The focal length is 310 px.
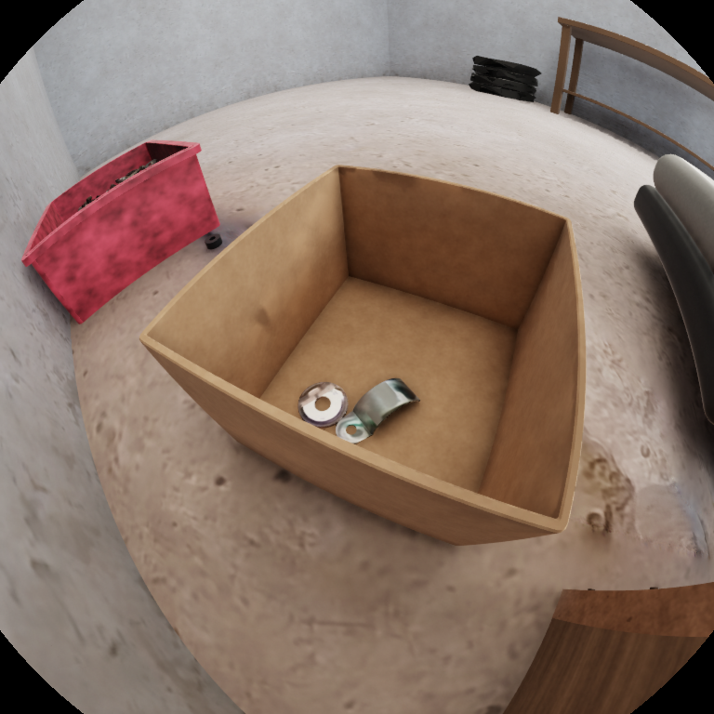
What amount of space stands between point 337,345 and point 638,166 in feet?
5.556

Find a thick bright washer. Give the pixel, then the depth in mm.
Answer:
[334,411], 239 mm

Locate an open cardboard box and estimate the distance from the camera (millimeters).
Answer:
(335,301), 313 millimeters

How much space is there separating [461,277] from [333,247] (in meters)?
0.123

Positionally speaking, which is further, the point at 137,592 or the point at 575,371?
the point at 137,592

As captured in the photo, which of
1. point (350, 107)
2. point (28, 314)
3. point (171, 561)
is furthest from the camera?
point (350, 107)

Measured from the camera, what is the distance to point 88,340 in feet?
1.067

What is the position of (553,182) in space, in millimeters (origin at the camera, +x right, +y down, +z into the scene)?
(457, -406, 539)

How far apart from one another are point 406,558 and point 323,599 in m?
0.065

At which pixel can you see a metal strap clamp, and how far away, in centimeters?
(390, 392), 23.0 centimeters

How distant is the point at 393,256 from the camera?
28.5cm

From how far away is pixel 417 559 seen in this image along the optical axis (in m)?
0.181

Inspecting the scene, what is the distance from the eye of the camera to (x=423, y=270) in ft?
0.925

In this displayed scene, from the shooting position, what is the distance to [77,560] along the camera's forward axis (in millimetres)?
115

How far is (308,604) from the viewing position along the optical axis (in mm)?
165

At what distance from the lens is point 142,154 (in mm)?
529

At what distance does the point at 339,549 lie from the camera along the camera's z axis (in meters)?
0.188

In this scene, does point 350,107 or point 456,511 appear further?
point 350,107

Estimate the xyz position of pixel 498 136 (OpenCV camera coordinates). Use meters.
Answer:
(0.466, -0.726, 0.764)

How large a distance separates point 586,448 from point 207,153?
1.179 meters
